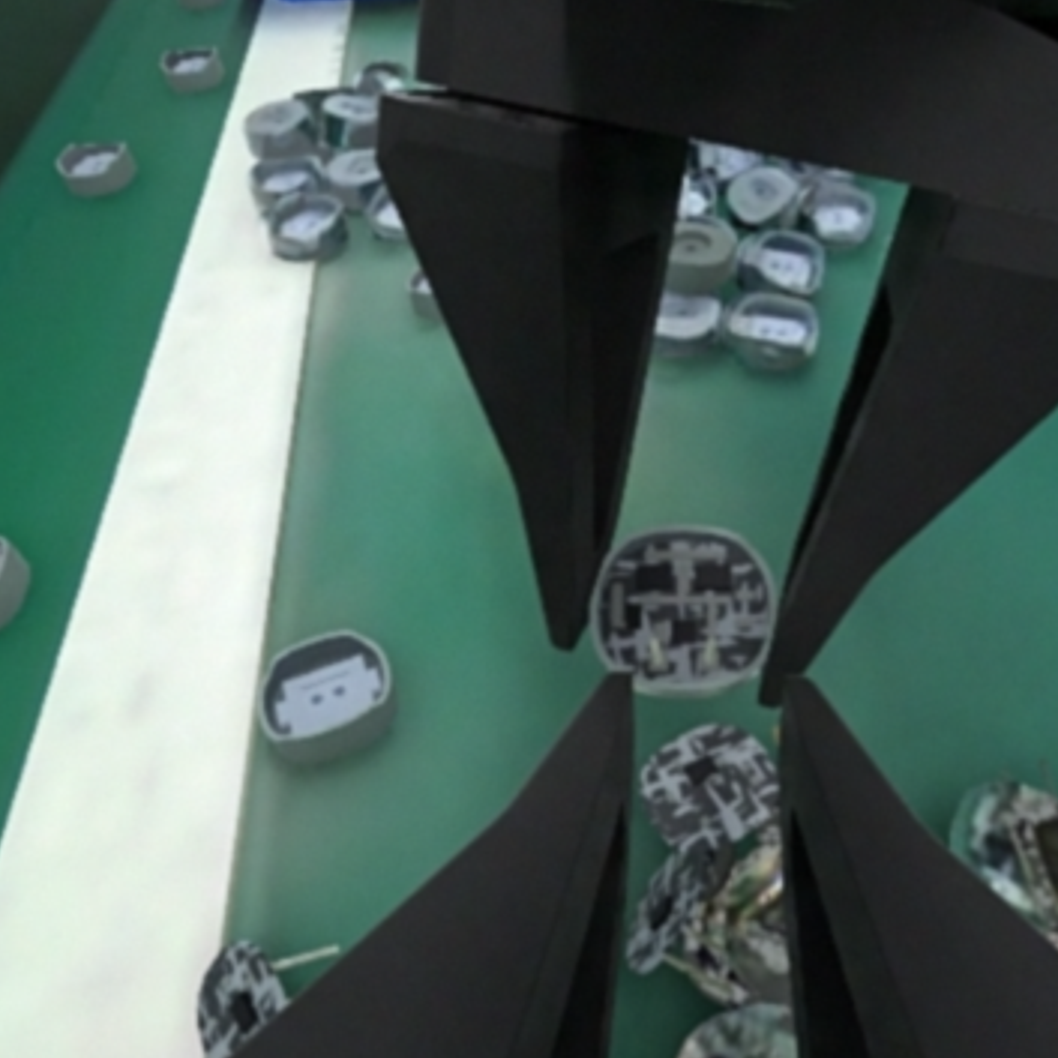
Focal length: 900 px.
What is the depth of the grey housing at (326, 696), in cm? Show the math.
Physical span ≈ 2.8 cm
Opposite edges: (300, 643), (353, 750)
Span in pixels = √((353 − 300)² + (750 − 643)²) = 119 px
Distance from the camera = focal length × physical span / span in pixels = 900 × 2.8 / 119 = 21.2 cm
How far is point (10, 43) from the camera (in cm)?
49.6
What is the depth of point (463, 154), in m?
0.084
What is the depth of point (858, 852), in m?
0.069
